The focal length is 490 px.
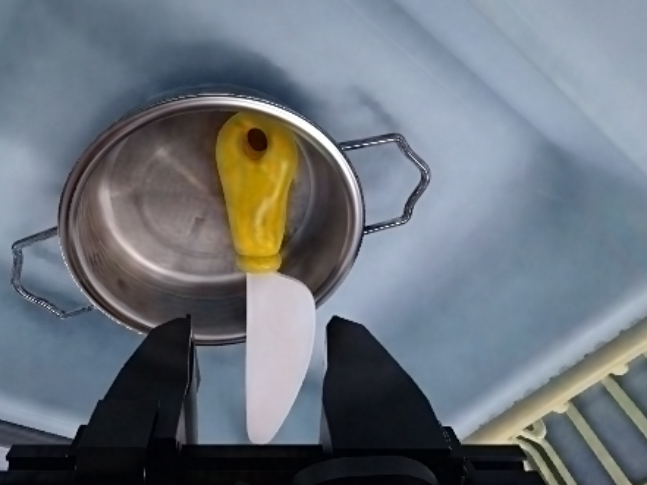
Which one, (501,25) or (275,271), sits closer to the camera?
(501,25)

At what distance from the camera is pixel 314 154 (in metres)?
0.180

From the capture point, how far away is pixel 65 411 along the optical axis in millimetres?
157

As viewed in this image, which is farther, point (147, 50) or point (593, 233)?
point (593, 233)

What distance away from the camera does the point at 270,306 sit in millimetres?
182

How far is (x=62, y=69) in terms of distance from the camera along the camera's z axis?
14.3 cm

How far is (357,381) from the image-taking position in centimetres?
10.3

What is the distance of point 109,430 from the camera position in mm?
81

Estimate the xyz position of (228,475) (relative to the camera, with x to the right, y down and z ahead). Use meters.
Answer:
(-0.018, 0.043, 0.087)

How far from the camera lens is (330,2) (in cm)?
15.2

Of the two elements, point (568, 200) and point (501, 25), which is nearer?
point (501, 25)

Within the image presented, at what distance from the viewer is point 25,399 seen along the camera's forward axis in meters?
0.150

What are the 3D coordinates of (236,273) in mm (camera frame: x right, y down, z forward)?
(-38, 13, 205)

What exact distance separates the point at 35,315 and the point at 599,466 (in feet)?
0.987

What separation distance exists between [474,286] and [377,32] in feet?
0.371

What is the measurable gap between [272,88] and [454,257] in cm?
11.1

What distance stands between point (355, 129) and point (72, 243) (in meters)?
0.106
